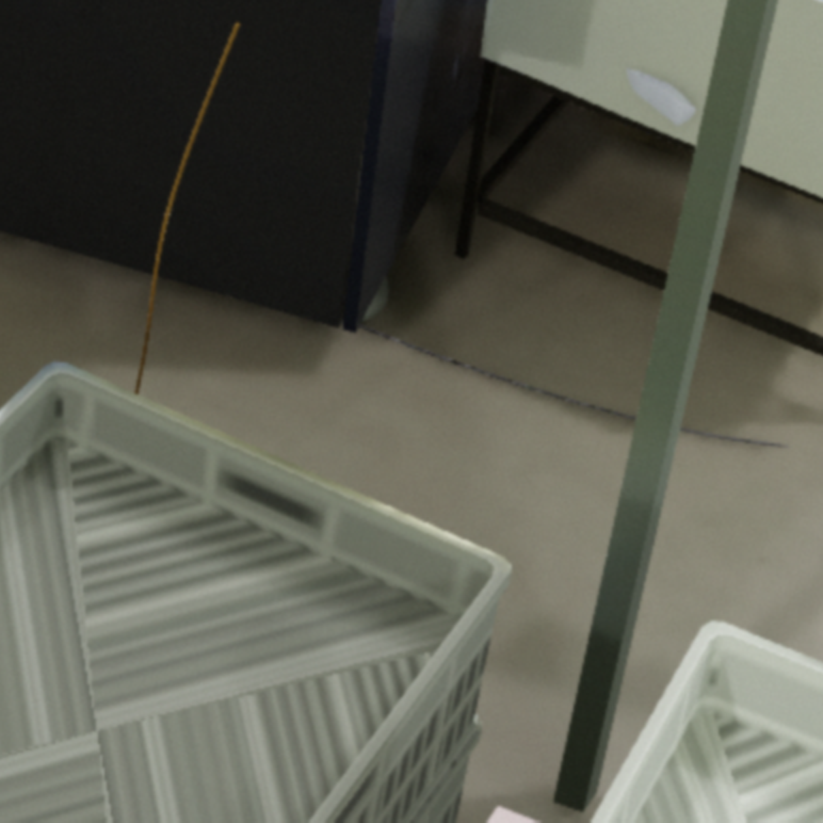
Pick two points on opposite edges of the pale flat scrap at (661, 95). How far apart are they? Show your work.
Real size ≈ 11.5 cm
Endpoints: (627, 68), (690, 118)
Size in the image = √((690 - 627)² + (118 - 68)²) = 80 px
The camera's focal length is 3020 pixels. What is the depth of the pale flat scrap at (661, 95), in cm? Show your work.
Depth = focal length × real size / size in the image = 3020 × 11.5 / 80 = 434.1 cm
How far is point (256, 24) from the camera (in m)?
4.056
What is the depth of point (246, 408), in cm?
431.7
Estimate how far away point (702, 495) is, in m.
4.356
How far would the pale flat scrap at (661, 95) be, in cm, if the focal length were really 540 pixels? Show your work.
Depth = focal length × real size / size in the image = 540 × 11.5 / 80 = 77.6 cm
